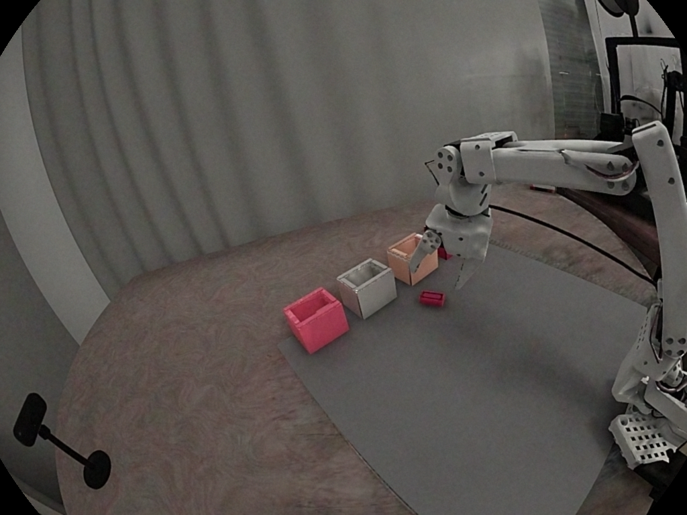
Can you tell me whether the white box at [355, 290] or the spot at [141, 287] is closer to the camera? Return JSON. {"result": "white box at [355, 290]"}
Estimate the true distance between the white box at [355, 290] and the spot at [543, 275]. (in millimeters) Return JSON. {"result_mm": 285}
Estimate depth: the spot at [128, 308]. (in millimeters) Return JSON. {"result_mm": 542}
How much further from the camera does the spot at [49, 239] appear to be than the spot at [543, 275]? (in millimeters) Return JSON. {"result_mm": 373}
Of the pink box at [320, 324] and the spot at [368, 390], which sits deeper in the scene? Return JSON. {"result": "pink box at [320, 324]"}
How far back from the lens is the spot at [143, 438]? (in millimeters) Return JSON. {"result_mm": 236}
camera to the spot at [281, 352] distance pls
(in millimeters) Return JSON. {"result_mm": 340}
